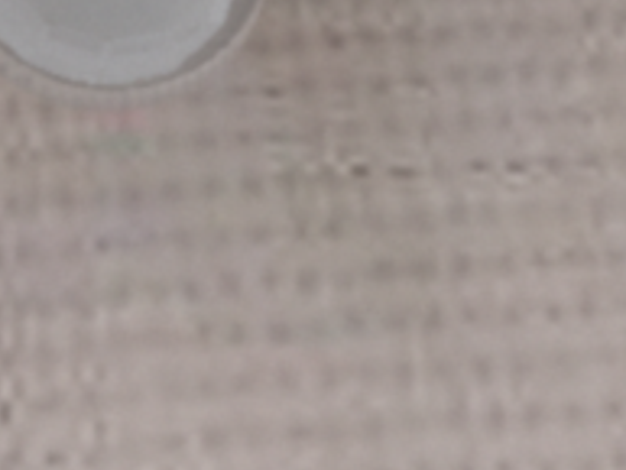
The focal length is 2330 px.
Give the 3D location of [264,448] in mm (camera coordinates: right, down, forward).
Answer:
(-10, 42, 457)

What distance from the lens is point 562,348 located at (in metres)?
0.468

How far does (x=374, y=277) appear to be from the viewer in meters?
0.476

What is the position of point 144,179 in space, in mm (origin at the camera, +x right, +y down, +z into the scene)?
(-35, -11, 486)

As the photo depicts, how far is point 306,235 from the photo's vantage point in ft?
1.575

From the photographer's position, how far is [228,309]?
471 mm

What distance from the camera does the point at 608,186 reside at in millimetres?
487

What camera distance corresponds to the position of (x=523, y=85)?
499 millimetres

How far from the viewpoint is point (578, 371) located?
0.466 meters

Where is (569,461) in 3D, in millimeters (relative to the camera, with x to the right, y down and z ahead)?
(50, 45, 456)

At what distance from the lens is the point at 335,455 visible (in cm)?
45.6

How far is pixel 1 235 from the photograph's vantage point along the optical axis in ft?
1.571
